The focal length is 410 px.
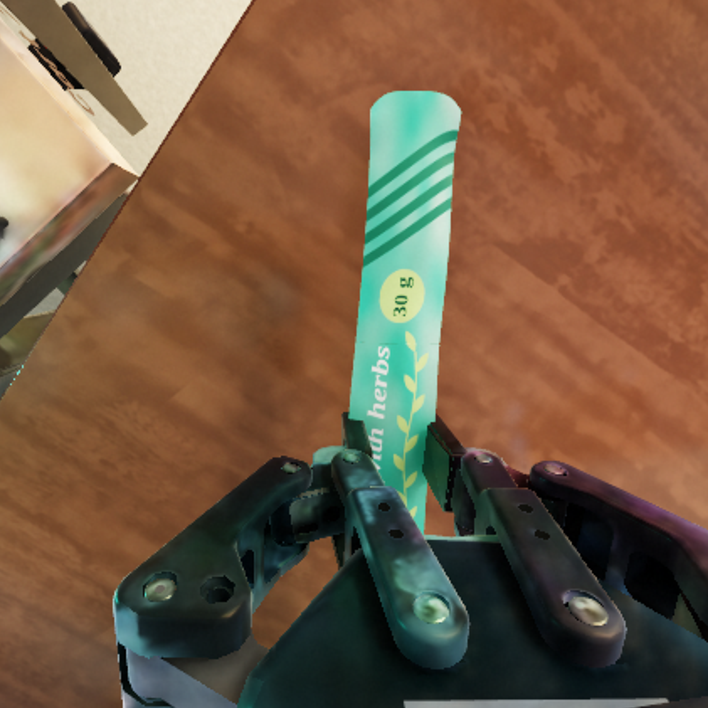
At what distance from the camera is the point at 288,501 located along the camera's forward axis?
11.0cm

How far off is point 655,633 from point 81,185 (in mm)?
238

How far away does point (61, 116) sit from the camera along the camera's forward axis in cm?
16.7

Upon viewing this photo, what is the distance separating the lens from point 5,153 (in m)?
0.17

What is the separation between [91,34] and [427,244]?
0.800 feet

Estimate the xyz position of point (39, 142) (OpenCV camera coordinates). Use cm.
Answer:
(-14.1, -9.5, 16.8)

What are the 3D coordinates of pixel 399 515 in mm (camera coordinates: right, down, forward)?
(9, 34, 89)

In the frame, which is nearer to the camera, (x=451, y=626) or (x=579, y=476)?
(x=451, y=626)

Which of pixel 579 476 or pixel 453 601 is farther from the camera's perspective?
pixel 579 476

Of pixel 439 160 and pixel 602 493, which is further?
pixel 439 160

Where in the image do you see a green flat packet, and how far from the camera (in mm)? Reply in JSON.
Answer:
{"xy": [426, 180], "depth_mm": 140}

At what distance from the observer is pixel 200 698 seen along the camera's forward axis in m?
0.07

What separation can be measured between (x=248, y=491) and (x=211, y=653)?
0.120 ft

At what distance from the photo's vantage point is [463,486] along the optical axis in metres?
0.13

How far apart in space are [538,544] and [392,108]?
0.13m

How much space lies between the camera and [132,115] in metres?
0.30

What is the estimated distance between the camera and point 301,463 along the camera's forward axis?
0.380 ft

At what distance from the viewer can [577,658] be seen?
6.7 cm
